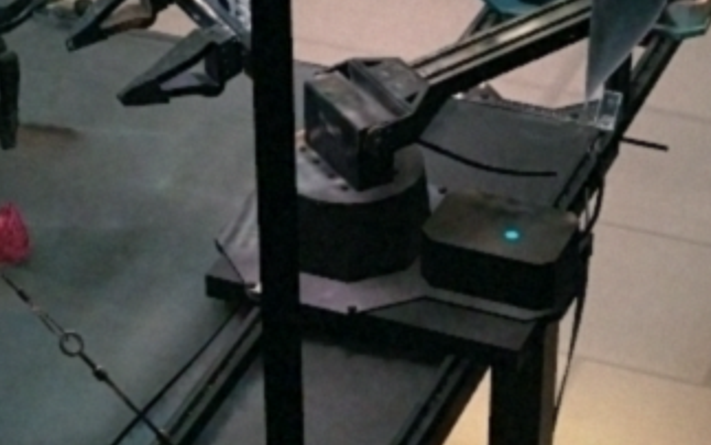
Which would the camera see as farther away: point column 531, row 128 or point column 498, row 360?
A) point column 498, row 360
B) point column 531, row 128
B
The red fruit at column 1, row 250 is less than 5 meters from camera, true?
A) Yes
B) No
A
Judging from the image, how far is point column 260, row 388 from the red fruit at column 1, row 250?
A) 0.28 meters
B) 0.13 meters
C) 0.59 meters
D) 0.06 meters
A
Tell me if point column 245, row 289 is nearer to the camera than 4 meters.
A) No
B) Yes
B
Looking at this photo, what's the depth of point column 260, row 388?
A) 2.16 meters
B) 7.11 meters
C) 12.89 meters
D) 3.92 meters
A
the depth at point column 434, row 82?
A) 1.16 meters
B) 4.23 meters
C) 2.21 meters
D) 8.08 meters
C
